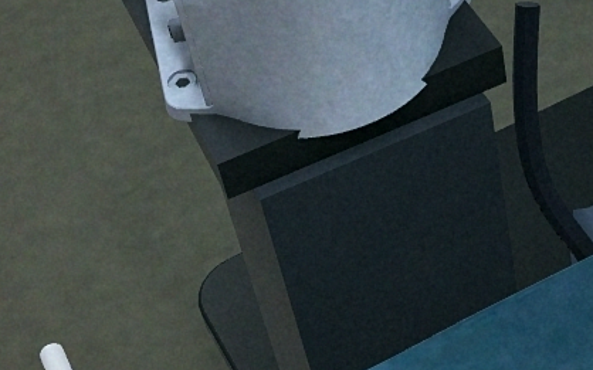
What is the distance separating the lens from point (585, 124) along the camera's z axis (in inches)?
64.90

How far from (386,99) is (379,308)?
0.160m

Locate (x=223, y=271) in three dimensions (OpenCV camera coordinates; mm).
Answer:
(-72, 85, 1602)

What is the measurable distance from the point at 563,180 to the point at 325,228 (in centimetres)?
72.8

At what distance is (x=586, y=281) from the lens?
79.9 centimetres

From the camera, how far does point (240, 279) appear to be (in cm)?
159.1

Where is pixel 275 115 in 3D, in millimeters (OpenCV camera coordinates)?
(-11, -37, 874)

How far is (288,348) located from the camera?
106.6 centimetres

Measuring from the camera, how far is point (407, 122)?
901 millimetres

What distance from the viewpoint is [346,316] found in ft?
3.189

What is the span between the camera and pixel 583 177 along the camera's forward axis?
5.244ft

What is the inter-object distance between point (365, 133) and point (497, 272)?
0.158 meters

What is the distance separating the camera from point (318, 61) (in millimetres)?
850

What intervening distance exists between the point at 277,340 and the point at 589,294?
370 mm

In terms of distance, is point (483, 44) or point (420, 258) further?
point (420, 258)

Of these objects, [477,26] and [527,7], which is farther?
[527,7]

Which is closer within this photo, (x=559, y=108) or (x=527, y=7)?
(x=527, y=7)

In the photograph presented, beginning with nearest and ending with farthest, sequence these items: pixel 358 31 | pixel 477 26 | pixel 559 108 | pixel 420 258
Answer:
pixel 358 31
pixel 477 26
pixel 420 258
pixel 559 108

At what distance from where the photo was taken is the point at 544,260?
1.536m

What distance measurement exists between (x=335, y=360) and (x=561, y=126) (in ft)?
2.368

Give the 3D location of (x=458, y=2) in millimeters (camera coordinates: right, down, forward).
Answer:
(92, -104, 918)

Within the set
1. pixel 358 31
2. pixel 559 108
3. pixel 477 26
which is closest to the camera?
pixel 358 31

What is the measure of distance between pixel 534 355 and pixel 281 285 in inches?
8.54
